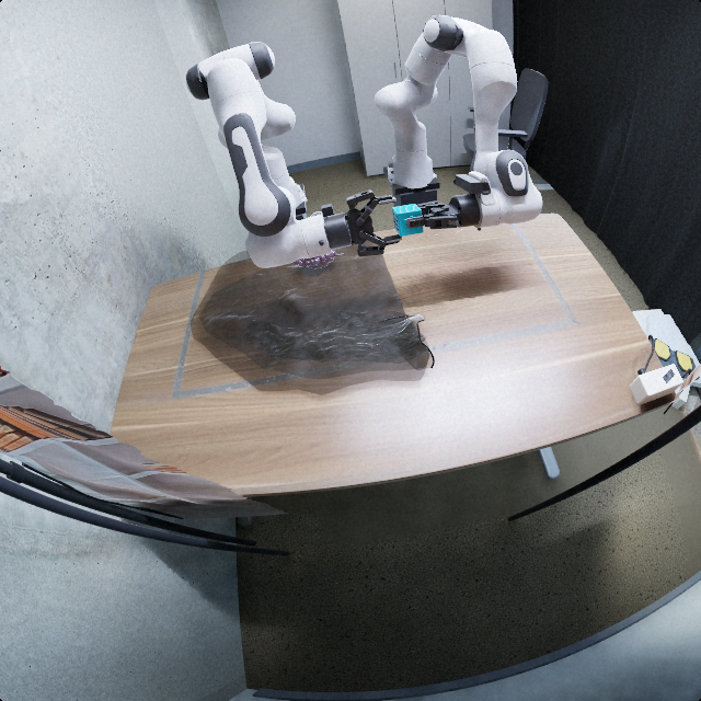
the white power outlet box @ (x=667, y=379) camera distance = 0.539 meters
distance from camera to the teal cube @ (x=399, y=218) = 0.681 meters
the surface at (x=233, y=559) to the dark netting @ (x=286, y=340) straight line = 1.118 meters
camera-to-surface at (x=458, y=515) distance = 1.272 meters
